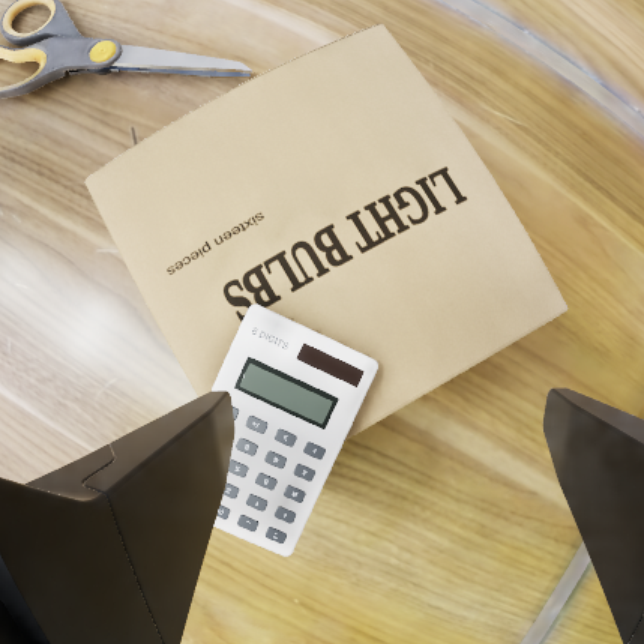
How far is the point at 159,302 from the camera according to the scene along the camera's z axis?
20.3 cm

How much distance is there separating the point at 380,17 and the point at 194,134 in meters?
0.180

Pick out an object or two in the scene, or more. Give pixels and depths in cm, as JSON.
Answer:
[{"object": "cardboard packing box", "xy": [422, 252], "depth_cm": 20.8}, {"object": "white calculator", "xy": [297, 427], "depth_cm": 19.6}]

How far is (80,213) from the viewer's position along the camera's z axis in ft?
0.947

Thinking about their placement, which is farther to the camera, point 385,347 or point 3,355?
point 3,355

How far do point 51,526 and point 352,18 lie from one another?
340 millimetres

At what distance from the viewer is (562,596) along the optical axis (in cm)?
29.1

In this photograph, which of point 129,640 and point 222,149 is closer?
point 129,640

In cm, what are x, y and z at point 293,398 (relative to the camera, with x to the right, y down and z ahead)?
(-1.1, 2.9, 19.6)

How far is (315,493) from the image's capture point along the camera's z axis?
0.639 feet

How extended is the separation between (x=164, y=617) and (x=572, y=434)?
0.266 ft

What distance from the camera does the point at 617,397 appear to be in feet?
0.986

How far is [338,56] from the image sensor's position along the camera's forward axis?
21.1 centimetres

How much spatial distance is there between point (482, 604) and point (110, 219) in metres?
0.304

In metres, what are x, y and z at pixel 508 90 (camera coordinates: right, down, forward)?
(0.116, -0.155, 0.308)

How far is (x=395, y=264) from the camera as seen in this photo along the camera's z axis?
0.680 ft

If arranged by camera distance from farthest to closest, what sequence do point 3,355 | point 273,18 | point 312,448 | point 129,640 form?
1. point 273,18
2. point 3,355
3. point 312,448
4. point 129,640

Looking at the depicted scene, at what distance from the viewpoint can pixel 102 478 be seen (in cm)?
6.5
